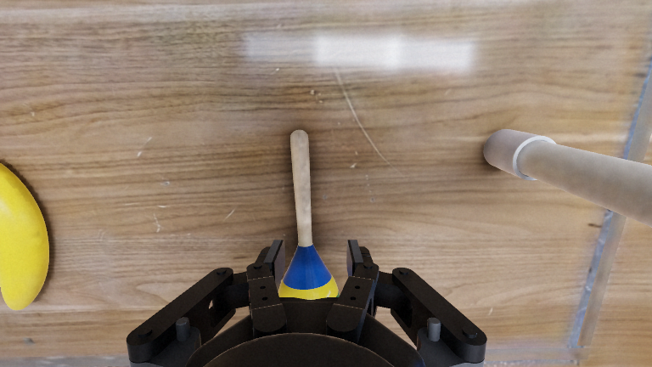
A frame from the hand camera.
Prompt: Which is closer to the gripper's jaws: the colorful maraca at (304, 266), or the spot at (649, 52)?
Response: the colorful maraca

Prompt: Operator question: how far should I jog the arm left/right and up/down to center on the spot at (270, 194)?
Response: left: 0.045 meters, then up: 0.024 meters

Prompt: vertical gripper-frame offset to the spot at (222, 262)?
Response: down: 0.049 meters

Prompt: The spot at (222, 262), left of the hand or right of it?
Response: left

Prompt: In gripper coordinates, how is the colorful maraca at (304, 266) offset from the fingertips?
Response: left: 0.012 meters, then down: 0.032 meters, then forward: 0.046 meters

